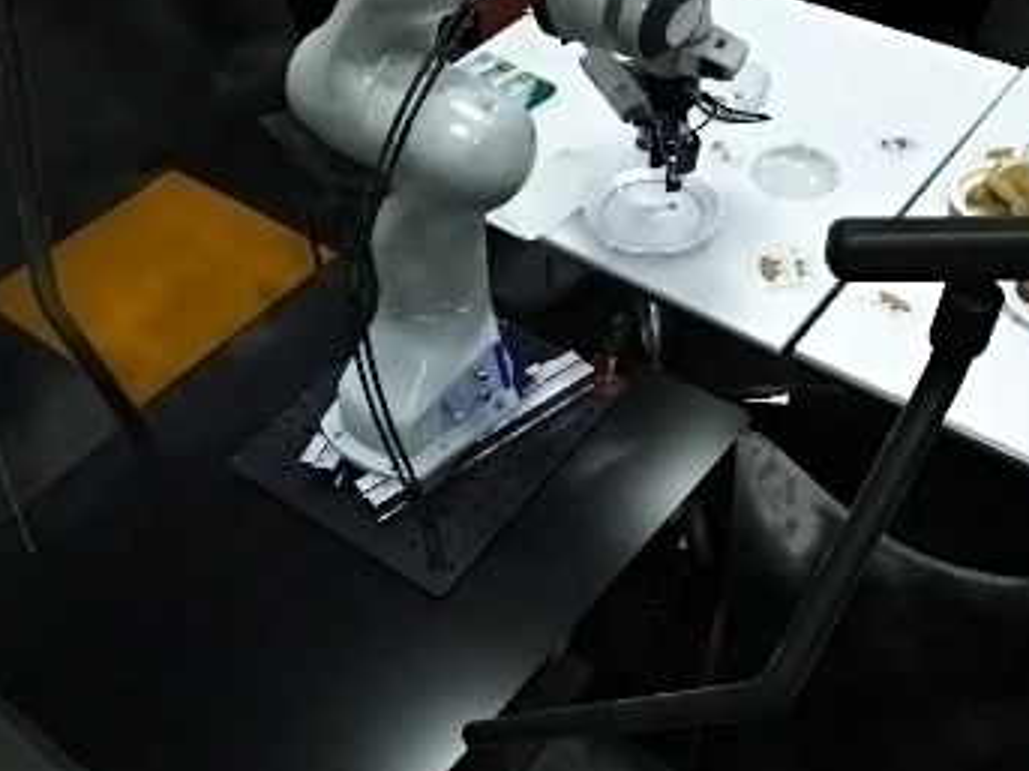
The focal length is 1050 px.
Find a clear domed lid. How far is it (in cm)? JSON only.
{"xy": [781, 172], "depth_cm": 146.2}
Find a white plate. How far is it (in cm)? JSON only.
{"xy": [607, 199], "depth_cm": 146.9}
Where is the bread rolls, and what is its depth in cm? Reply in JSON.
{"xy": [1027, 190], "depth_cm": 134.3}
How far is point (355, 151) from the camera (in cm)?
91.2
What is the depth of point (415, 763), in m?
0.936
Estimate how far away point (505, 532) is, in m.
1.099
